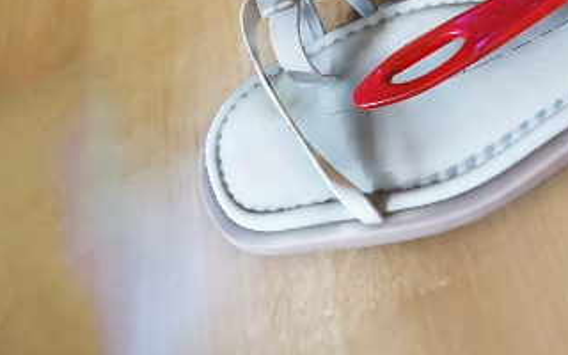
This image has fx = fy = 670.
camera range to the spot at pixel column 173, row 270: 24.5 cm
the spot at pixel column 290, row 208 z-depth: 21.6 cm
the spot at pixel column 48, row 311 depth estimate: 26.9 cm
